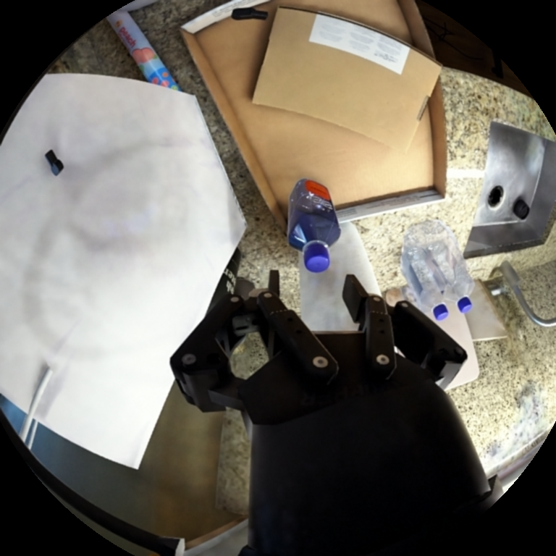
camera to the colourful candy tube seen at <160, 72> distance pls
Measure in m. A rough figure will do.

0.17 metres from the camera.

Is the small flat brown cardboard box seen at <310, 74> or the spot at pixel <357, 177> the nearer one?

Pretty sure it's the small flat brown cardboard box seen at <310, 74>.

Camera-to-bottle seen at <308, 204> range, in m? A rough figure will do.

0.27 metres, roughly.

